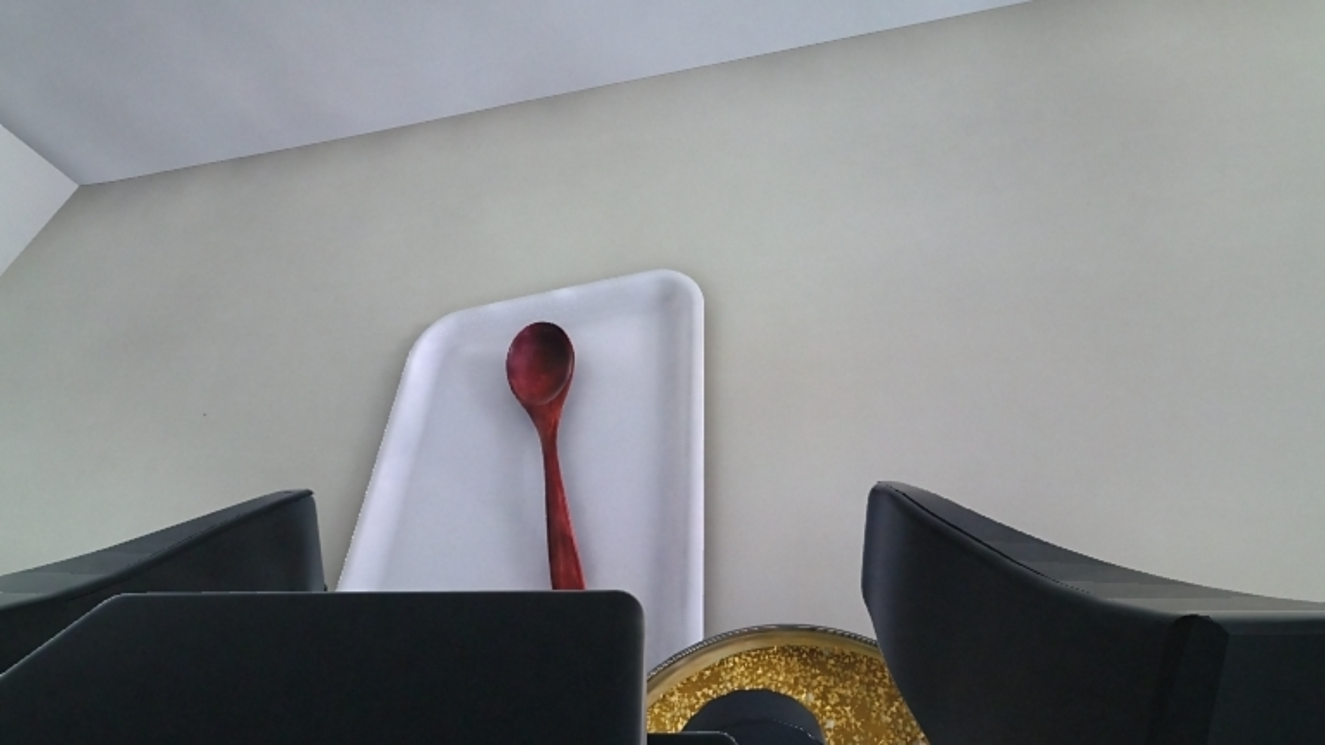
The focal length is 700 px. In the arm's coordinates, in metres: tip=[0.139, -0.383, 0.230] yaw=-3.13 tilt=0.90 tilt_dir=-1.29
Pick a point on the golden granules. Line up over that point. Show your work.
Golden granules: pixel (841, 735)
Spot straight below the gripper: (759, 691)
Gap right in the image ~ 0.025 m
Gap up in the image ~ -0.013 m
Image right, in the arm's axes = (cos(yaw), sin(yaw)) = (cos(-3.13), sin(-3.13)) = (-1.000, -0.012)
Image up, in the arm's axes = (-sin(yaw), cos(yaw)) = (0.012, -1.000)
Move = gap right * image right + gap up * image up = 0.025 * (-1.000, -0.012) + (-0.013) * (0.012, -1.000) = (-0.025, 0.013) m
Goal = tip + move = (0.139, -0.383) + (-0.025, 0.013) = (0.114, -0.370) m
Length of the move = sqrt((-0.025)**2 + 0.013**2) = 0.028 m
Already lined up (within 0.02 m)? 0.028 >= 0.02, so no
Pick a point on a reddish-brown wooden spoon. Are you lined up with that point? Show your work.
Reddish-brown wooden spoon: pixel (530, 356)
Spot straight below the gripper: (759, 691)
Gap right in the image ~ -0.129 m
Gap up in the image ~ 0.197 m
Image right, in the arm's axes = (cos(yaw), sin(yaw)) = (cos(-3.13), sin(-3.13)) = (-1.000, -0.012)
Image up, in the arm's axes = (-sin(yaw), cos(yaw)) = (0.012, -1.000)
Move = gap right * image right + gap up * image up = -0.129 * (-1.000, -0.012) + 0.197 * (0.012, -1.000) = (0.131, -0.195) m
Goal = tip + move = (0.139, -0.383) + (0.131, -0.195) = (0.270, -0.578) m
Length of the move = sqrt(0.131**2 + (-0.195)**2) = 0.235 m
Lined up (within 0.02 m)? 0.235 >= 0.02, so no
